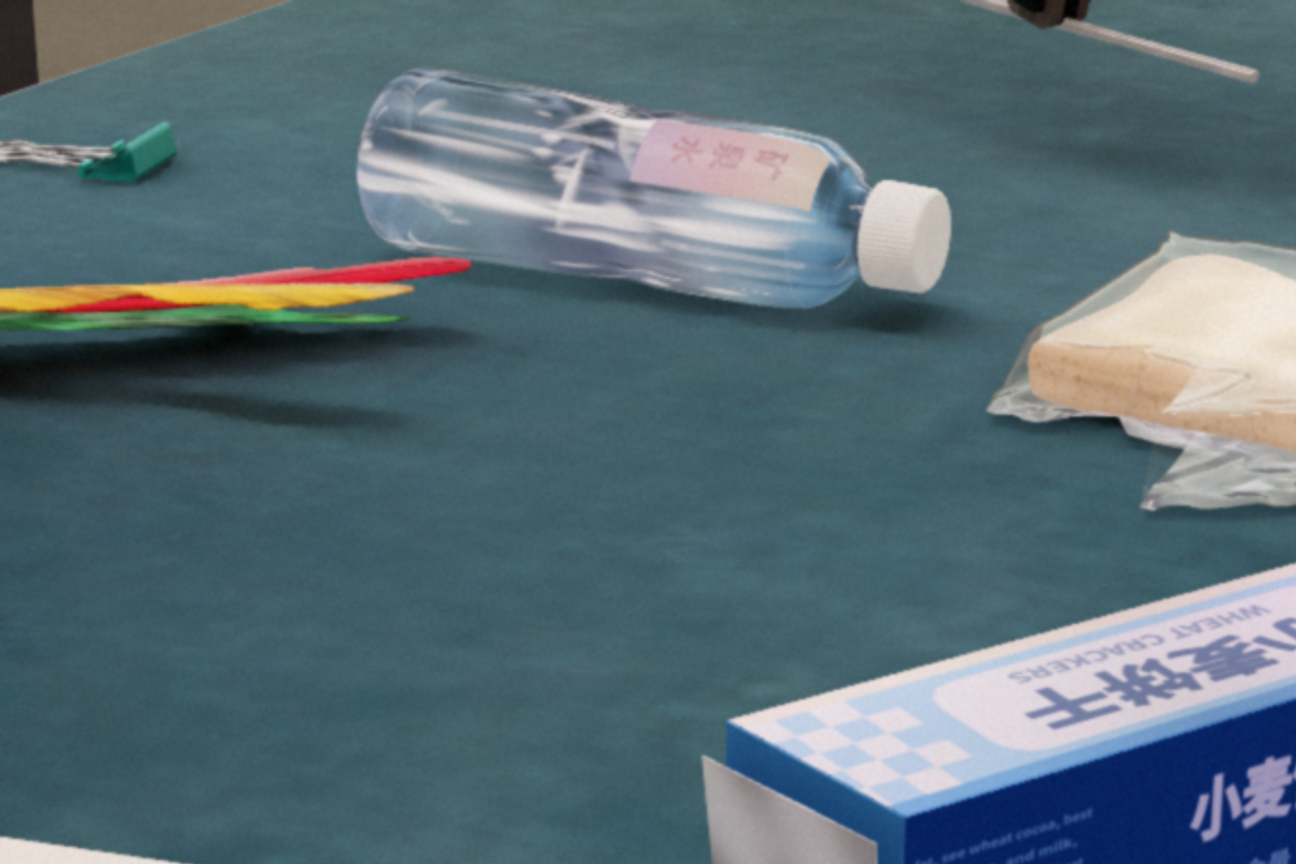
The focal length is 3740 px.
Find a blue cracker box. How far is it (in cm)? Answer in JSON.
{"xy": [1211, 700], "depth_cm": 73.7}
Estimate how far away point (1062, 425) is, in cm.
103.5
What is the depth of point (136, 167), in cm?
122.6
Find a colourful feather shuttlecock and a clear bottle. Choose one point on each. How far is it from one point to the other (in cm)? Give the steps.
Colourful feather shuttlecock: pixel (64, 305), depth ≈ 101.4 cm
Clear bottle: pixel (688, 177), depth ≈ 109.8 cm
Difference across the image ≈ 17.0 cm
Depth difference = 109.8 - 101.4 = 8.4 cm
Straight-line distance = √(difference across the image² + depth difference²) = √(17.0² + 8.4²) = 19.0 cm
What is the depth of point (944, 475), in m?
0.995
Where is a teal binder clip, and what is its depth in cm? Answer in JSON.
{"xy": [128, 165], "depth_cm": 124.3}
